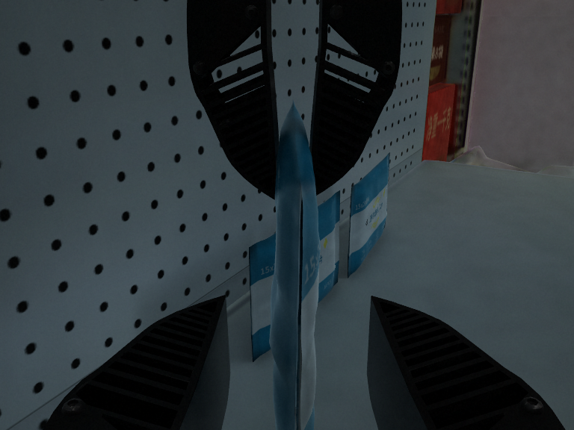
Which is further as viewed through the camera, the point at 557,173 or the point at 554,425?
the point at 557,173

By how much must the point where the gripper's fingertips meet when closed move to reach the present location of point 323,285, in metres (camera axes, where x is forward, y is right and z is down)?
(0.293, 0.026, 0.024)

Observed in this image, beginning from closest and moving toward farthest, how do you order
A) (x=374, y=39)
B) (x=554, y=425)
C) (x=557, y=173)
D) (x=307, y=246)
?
(x=554, y=425) < (x=307, y=246) < (x=374, y=39) < (x=557, y=173)

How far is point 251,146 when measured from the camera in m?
0.167

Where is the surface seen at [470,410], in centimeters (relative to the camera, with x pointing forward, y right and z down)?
(10.0, 3.4, 3.6)

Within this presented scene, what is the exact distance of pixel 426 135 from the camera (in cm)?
183.0

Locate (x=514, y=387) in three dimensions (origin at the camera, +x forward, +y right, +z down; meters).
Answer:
(0.103, 0.043, 0.032)

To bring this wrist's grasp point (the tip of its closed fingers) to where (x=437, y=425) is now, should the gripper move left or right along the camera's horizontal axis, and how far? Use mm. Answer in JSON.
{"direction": "right", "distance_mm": 24}

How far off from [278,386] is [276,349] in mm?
11

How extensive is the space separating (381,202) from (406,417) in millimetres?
444

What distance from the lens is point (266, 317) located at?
36.5 cm

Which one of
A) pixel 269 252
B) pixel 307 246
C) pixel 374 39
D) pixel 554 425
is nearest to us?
pixel 554 425

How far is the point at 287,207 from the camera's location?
11.6 cm

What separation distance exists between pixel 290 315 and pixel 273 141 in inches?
2.49

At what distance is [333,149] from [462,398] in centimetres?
9.5

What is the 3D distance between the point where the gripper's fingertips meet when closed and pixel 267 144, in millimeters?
64

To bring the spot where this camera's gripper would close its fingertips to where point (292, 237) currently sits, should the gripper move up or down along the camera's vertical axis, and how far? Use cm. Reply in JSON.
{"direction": "up", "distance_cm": 2.7}

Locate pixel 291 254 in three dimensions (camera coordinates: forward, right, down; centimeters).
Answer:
(11.6, 0.1, 0.8)

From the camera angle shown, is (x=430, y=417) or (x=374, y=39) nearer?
(x=430, y=417)

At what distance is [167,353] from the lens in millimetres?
112

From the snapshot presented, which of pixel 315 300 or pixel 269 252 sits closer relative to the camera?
pixel 315 300

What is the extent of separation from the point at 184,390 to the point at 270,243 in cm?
25.3

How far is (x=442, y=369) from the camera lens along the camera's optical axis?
0.106 meters

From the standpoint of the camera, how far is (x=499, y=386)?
0.101 m

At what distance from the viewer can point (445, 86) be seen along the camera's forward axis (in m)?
1.932

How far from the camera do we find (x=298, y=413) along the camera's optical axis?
0.376 ft

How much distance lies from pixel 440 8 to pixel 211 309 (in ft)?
6.064
